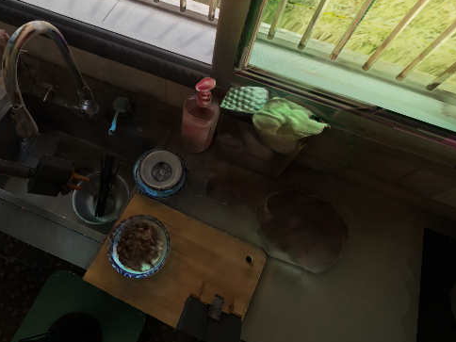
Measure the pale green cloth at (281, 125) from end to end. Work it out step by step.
Real size ≈ 13.5 cm
Endpoints: (262, 138), (306, 109)
Apparent size = √((306 - 262)² + (138 - 109)²) = 53 px
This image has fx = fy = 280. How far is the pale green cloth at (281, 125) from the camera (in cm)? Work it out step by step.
Depth = focal length × real size / apparent size = 280 × 13.5 / 53 = 71.3 cm
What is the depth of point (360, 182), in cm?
93.9
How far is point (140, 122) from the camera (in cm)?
102.0
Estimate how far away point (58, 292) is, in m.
1.282
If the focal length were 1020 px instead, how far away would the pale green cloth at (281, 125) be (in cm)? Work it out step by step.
Depth = focal length × real size / apparent size = 1020 × 13.5 / 53 = 259.8 cm
